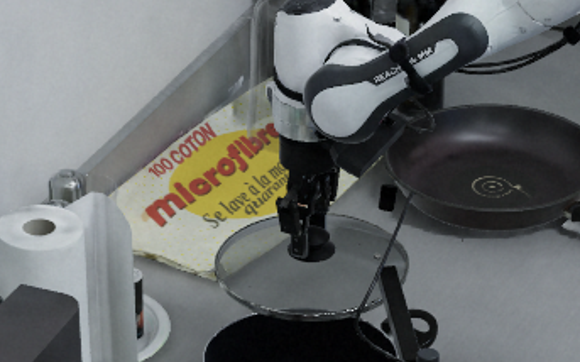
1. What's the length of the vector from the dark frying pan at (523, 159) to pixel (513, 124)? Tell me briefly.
Estimated: 0.06 meters.
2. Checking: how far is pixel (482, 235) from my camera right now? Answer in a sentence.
It's roughly 4.84 meters from the lens.
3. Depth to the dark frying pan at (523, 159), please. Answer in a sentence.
That's 5.02 meters.
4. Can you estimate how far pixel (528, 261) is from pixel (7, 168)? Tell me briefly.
Around 0.73 meters.
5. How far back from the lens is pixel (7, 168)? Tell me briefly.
4.61 meters, roughly.
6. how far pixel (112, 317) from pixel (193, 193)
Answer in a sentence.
It comes to 0.51 meters.
